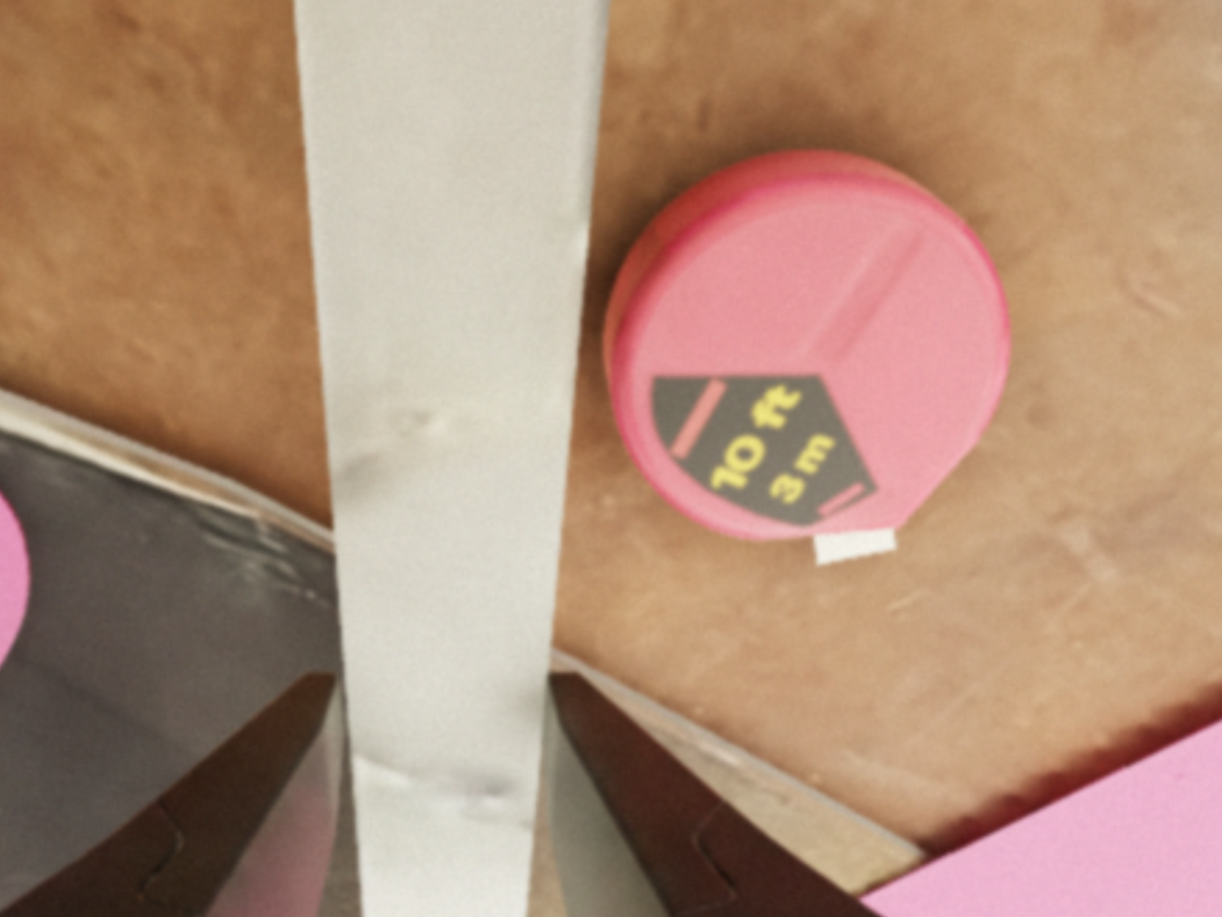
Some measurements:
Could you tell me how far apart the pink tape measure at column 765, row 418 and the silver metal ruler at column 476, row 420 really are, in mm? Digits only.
68

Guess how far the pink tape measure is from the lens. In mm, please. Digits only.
161

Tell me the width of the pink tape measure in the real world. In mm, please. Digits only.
57

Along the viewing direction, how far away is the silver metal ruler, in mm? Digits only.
109

